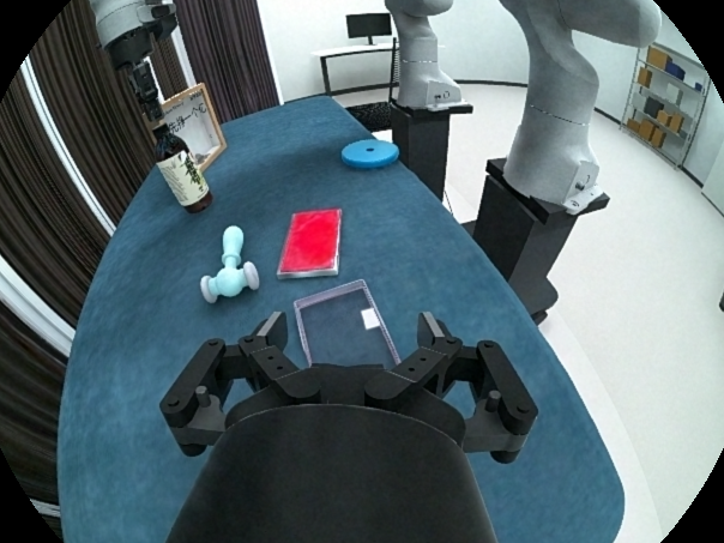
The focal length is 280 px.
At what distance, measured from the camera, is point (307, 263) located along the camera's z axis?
337 millimetres

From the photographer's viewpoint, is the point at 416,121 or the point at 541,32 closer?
the point at 541,32

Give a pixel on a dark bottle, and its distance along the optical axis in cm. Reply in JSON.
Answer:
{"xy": [195, 189], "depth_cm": 43.8}

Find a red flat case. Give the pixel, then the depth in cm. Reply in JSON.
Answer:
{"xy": [317, 251], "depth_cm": 34.9}

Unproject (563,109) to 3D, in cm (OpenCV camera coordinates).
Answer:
(27.5, -22.2, 26.0)

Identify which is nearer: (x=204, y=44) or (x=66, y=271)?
(x=66, y=271)

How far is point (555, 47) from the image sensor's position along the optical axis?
0.212 m

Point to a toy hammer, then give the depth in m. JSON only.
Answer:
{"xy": [213, 287], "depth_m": 0.305}

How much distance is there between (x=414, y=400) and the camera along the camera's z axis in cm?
8.8

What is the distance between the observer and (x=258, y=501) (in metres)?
0.029

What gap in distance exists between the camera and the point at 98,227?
568mm

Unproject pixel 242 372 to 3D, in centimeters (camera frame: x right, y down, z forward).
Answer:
(-6.0, 5.1, 12.5)

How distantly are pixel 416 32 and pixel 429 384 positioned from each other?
80.4cm

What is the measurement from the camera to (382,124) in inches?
51.84

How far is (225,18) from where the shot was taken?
939 mm

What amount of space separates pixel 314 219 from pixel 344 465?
14.80 inches

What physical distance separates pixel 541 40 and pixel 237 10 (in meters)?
1.656

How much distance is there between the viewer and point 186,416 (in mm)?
75

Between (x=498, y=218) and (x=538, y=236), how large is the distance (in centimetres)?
8.8

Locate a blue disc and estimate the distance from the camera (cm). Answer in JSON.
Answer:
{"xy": [359, 151], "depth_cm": 51.7}

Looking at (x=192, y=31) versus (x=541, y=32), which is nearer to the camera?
(x=541, y=32)
